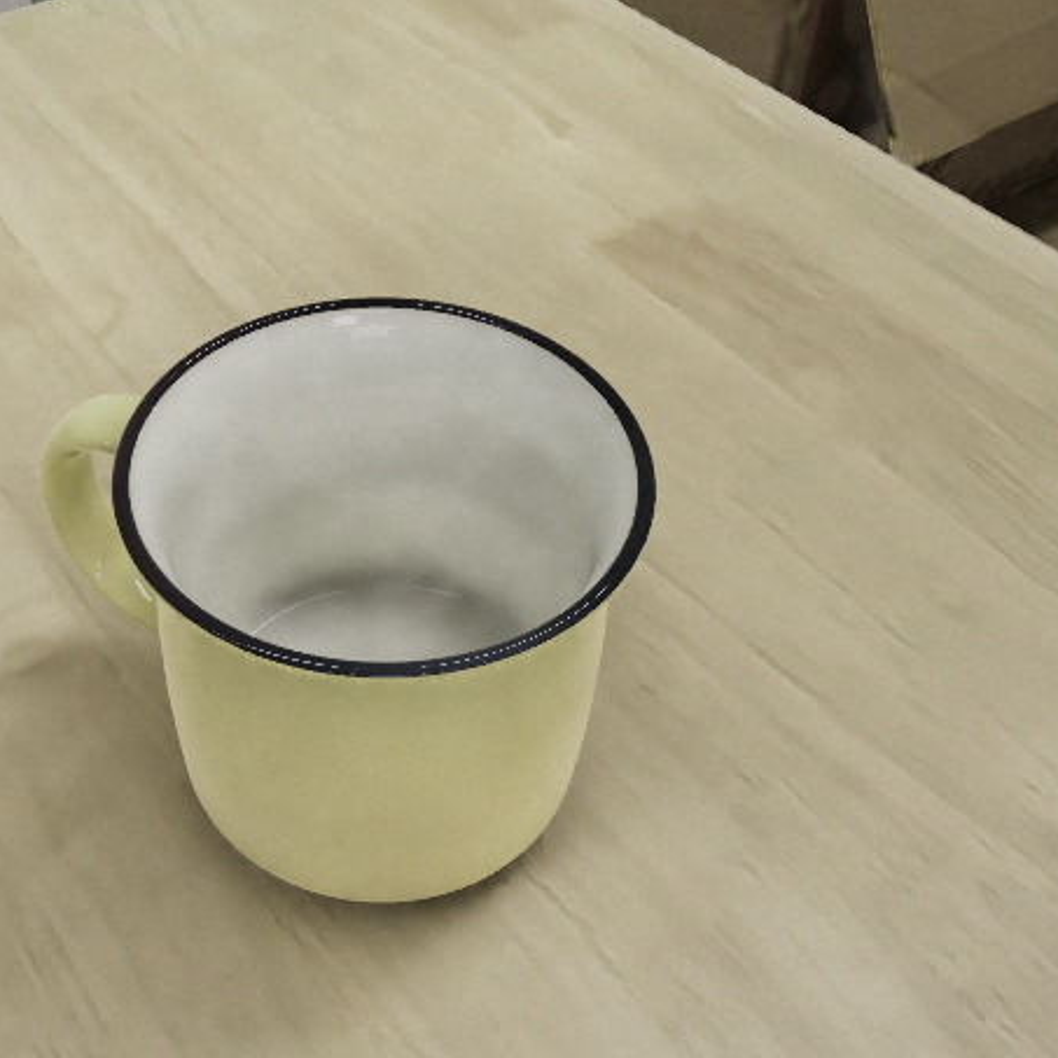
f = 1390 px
Query: Width across the yellow mug at <412, 636>, please. Use metres. Digits only.
Result: 0.099
Query: What is the depth value of the yellow mug at <412, 636>? Use metres. Digits only.
Result: 0.316
